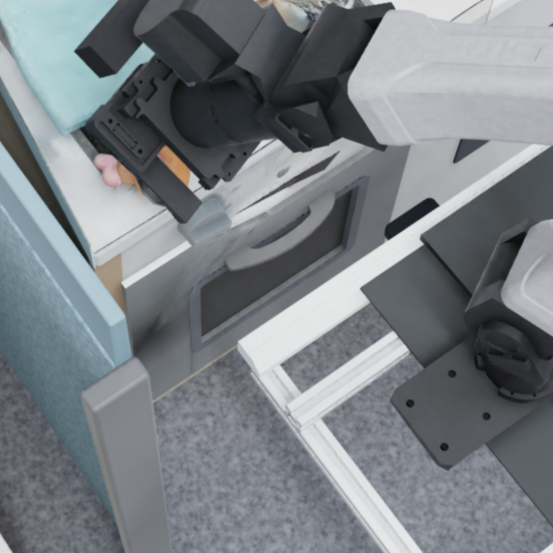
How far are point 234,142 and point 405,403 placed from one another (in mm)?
249

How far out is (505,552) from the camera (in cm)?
161.5

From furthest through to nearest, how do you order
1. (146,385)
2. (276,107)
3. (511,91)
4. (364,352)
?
(364,352)
(146,385)
(276,107)
(511,91)

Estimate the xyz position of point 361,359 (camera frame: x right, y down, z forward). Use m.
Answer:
(0.065, 0.063, 1.038)

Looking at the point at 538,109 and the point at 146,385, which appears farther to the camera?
the point at 146,385

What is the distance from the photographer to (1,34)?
1.11 m

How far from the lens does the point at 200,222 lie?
1107mm

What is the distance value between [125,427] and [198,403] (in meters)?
0.74

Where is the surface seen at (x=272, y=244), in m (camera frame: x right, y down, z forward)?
(-0.004, -0.030, 1.240)

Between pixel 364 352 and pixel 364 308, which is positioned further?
pixel 364 308

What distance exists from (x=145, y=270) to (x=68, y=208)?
12.6 centimetres

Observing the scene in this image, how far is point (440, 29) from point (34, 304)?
1.508 feet

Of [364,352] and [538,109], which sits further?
[364,352]

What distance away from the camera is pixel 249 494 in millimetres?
1629

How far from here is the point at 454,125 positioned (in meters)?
0.74

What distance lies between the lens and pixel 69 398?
48.90 inches

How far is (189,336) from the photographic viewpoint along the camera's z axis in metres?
1.35

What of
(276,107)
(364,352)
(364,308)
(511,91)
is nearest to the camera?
(511,91)

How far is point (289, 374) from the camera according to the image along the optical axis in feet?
5.54

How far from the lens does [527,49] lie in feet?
2.28

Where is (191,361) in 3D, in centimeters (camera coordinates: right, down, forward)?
(-8.9, 8.9, 141.4)

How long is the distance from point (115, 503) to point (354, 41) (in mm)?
481

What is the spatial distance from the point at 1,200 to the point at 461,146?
651mm
